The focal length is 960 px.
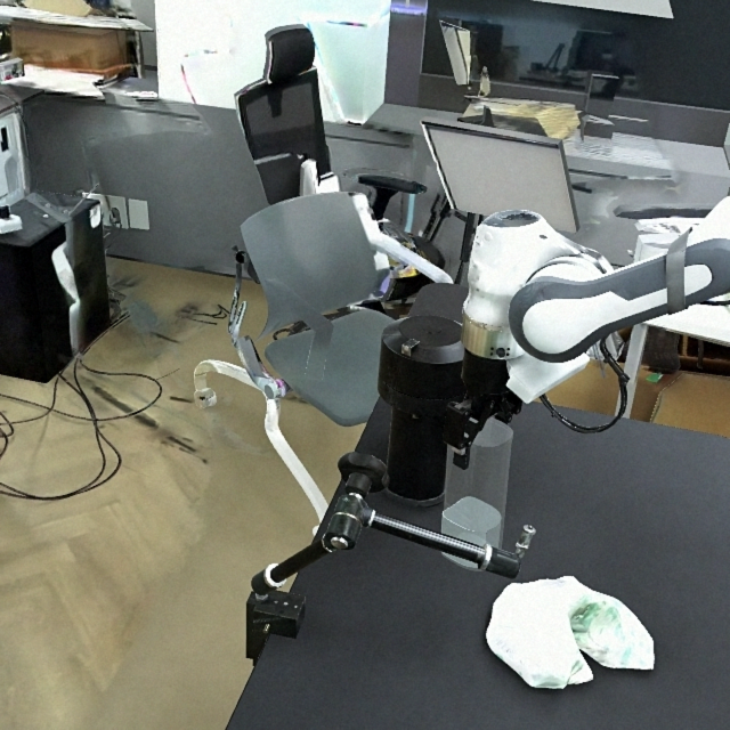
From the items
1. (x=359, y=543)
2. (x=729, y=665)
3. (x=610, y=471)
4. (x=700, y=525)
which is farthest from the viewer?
(x=610, y=471)

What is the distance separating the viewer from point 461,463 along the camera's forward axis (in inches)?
50.87

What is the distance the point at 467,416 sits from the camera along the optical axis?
1235 millimetres

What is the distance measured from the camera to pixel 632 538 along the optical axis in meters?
1.54

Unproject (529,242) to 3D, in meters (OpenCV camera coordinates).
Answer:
(0.195, -0.145, 1.138)

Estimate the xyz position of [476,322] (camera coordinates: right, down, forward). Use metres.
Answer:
(0.139, -0.053, 1.196)

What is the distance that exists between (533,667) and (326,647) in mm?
276

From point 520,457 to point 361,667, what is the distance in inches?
22.85

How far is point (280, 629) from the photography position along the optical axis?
51.45 inches

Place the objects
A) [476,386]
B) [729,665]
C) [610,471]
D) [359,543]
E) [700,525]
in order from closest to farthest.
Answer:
[476,386] → [729,665] → [359,543] → [700,525] → [610,471]

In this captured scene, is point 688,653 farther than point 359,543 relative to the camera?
No

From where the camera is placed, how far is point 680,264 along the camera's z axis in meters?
1.00

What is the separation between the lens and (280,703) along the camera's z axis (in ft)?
3.98

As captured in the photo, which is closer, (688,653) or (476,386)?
(476,386)

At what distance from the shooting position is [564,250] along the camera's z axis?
114.0 cm

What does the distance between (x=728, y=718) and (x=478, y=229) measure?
0.71m

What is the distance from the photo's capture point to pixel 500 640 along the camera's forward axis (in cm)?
129.5

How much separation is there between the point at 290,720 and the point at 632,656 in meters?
0.47

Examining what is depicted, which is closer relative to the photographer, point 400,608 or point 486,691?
point 486,691

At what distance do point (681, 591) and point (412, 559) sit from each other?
0.41m

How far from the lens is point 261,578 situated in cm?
128.1

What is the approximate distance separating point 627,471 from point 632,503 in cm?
9.4

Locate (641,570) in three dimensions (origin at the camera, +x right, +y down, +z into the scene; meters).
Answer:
(0.426, 0.317, 1.479)
